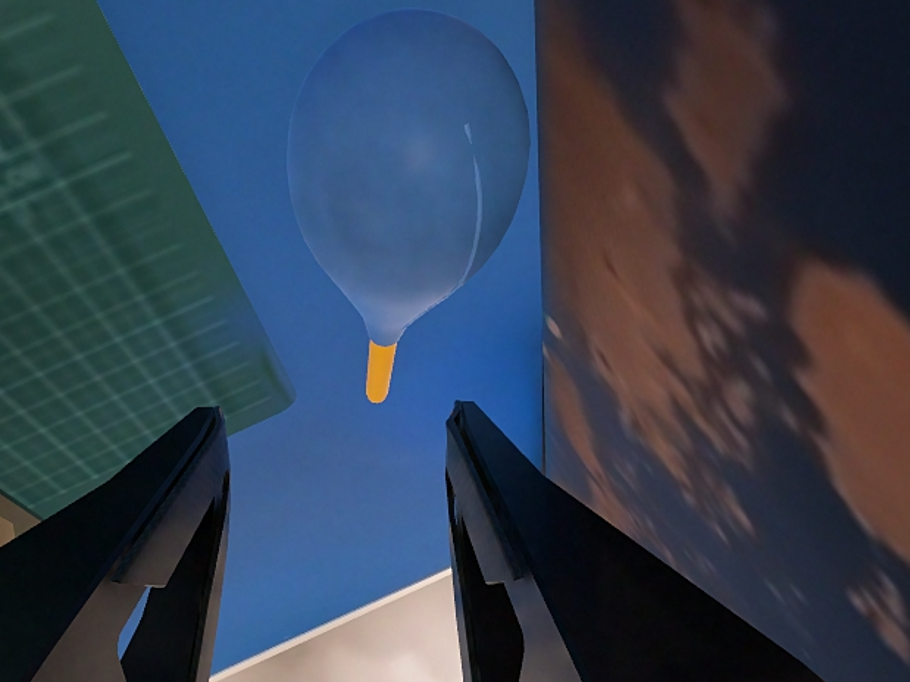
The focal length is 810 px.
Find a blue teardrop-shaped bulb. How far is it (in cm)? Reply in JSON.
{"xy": [413, 216], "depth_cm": 13.6}
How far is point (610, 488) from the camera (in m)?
0.256
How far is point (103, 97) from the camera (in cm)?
14.4
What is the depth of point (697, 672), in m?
0.068
